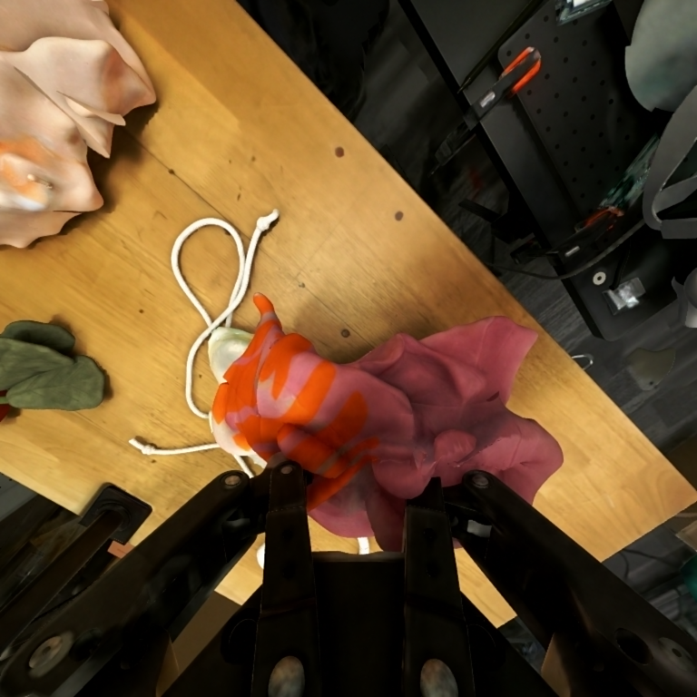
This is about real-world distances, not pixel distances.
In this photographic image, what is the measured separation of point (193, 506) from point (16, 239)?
1.161ft

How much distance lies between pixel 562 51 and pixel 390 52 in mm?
884

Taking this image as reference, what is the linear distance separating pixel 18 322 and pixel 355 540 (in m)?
0.465

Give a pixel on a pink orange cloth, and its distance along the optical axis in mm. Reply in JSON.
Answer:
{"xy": [367, 469], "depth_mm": 115}

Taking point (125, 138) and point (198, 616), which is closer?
point (125, 138)

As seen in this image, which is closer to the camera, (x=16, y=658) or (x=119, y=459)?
(x=16, y=658)

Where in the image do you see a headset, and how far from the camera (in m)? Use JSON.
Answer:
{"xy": [670, 157], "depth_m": 0.291}

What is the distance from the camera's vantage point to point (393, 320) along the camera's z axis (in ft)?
0.963

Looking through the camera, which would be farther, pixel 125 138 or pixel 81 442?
pixel 81 442

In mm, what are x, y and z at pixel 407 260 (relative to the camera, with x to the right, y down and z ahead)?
(62, -93, 276)

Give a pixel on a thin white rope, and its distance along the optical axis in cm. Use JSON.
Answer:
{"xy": [246, 266], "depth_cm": 26.6}

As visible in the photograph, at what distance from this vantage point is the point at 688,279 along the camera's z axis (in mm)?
343

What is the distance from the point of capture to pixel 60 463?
0.346 m

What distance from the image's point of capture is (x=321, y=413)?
0.110 meters

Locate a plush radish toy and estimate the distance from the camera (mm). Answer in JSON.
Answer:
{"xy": [75, 381], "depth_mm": 293}

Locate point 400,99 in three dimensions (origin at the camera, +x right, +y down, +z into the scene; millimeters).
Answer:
(187, -893, 945)

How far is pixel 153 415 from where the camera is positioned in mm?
326

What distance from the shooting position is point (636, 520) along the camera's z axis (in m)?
0.372

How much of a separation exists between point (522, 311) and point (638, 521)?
0.368 metres

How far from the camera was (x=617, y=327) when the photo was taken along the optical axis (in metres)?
0.439

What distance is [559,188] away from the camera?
37.7 centimetres
